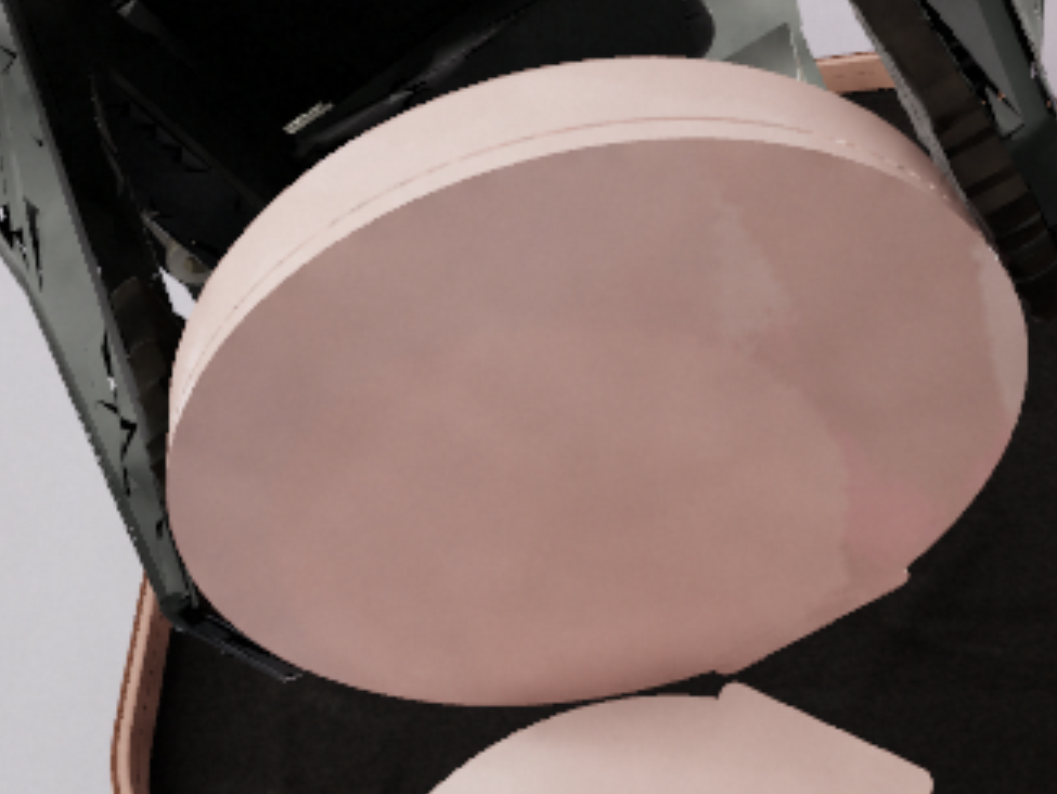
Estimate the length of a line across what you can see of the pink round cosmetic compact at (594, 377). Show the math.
Actual span ≈ 5.4 cm
Opposite edges: (166, 461), (1017, 296)
Apparent span = √((1017 - 166)² + (461 - 296)²) = 867 px
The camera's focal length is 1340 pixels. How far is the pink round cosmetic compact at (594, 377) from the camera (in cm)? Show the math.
Depth = focal length · actual span / apparent span = 1340 · 5.4 / 867 = 8.3 cm
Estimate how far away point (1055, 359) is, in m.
0.535
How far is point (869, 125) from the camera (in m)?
0.079
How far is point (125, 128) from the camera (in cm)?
13.7
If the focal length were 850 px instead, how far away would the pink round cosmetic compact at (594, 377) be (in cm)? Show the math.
Depth = focal length · actual span / apparent span = 850 · 5.4 / 867 = 5.3 cm
